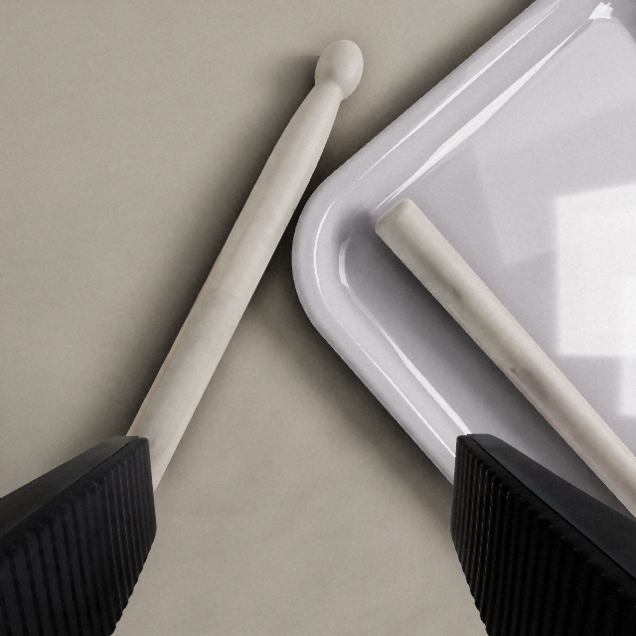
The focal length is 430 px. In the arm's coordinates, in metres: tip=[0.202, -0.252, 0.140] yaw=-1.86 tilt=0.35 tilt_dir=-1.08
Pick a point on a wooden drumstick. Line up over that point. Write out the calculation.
Wooden drumstick: at (521, 348)
Going straight down, the gripper lands at: (261, 414)
Offset right in the image ≈ 0.081 m
Offset up in the image ≈ 0.021 m
Image right, in the arm's axes = (cos(yaw), sin(yaw)) = (cos(-1.86), sin(-1.86)) = (-0.285, -0.958)
Image up, in the arm's axes = (-sin(yaw), cos(yaw)) = (0.958, -0.285)
Move = offset right · image right + offset up · image up = 0.081 · (-0.285, -0.958) + 0.021 · (0.958, -0.285) = (-0.003, -0.084) m
Goal = tip + move = (0.202, -0.252) + (-0.003, -0.084) = (0.199, -0.336) m
Length of the move = √((-0.003)² + (-0.084)²) = 0.084 m
Lined up to begin with (within 0.02 m)? 0.084 ≥ 0.02, so no
